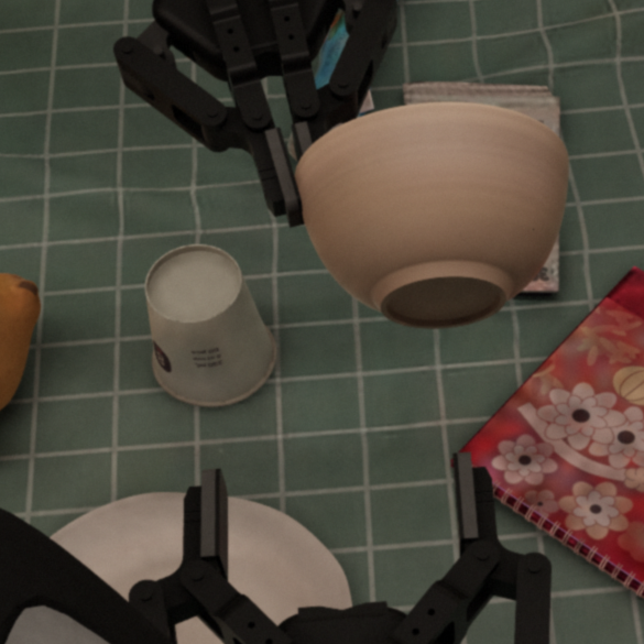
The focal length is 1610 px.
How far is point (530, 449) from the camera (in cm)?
91.6
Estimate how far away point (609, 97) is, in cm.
106.4
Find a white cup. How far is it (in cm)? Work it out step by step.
Pixel: (200, 353)
Edge pixels: (203, 244), (218, 407)
Size in pixels = sqrt((218 - 203)^2 + (407 - 244)^2) = 164 px
True size ≈ 9.6 cm
Depth = focal length * true size / size in pixels = 1610 * 9.6 / 164 = 94.2 cm
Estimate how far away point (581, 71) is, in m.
1.072
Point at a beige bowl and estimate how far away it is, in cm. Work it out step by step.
Pixel: (402, 249)
Edge pixels: (311, 239), (567, 188)
Size in pixels = sqrt((567 - 311)^2 + (239 - 188)^2) = 261 px
True size ≈ 10.8 cm
Depth = focal length * true size / size in pixels = 1610 * 10.8 / 261 = 66.6 cm
